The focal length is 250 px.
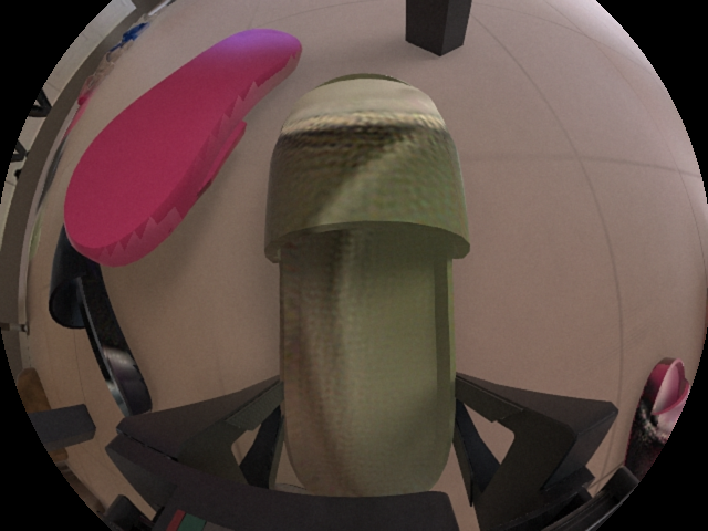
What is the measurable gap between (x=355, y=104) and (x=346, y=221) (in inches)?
2.36

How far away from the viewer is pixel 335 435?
0.09m

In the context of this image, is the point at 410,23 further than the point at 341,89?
Yes

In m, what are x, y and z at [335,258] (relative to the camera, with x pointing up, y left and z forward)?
(0.003, 0.008, 0.109)

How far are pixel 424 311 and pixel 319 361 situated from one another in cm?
5.0

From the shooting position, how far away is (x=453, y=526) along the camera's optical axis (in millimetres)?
20

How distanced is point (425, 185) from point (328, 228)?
0.03 metres

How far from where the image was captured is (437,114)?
10.2 centimetres

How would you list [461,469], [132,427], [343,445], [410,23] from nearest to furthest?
[132,427] < [461,469] < [343,445] < [410,23]

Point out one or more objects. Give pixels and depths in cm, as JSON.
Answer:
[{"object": "green slipper", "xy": [377, 313], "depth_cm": 10.2}, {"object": "pink slipper", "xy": [191, 126], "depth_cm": 10.5}, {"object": "black slipper", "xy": [76, 282], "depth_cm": 15.8}]

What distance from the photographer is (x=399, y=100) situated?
91 millimetres

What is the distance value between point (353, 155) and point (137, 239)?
0.11 m

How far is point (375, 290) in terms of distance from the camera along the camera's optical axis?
10.5 centimetres

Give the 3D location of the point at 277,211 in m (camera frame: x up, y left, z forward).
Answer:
(0.018, 0.026, 0.079)

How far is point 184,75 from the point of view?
10.9cm

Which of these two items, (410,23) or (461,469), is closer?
(461,469)

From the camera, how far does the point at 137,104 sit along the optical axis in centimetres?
9.2

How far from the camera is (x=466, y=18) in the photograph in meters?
0.12
